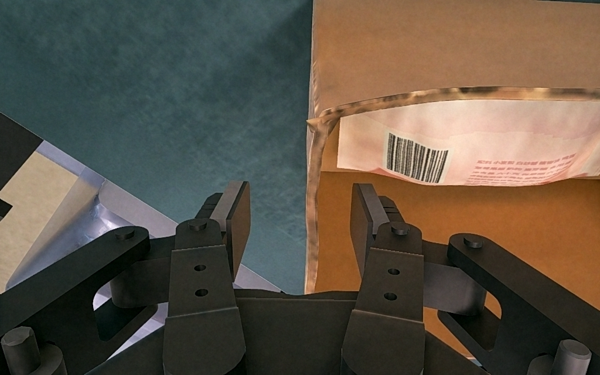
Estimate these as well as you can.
**Out of point (139, 53) and point (226, 139), which one is the farther away? Answer in a sentence.**
It would be point (226, 139).

**What's the depth of point (94, 74) in this frame? Tell me briefly.**
Approximately 10.5 in.

**Point (91, 179) — depth? Tell me briefly.**
Approximately 21.6 in.

**Depth reading at point (226, 322)? Answer in a sentence.**
It's roughly 2.6 in from the lens.

**If I'm looking through this camera, how far away is point (482, 269)? Tell me briefly.**
About 3.9 in from the camera.

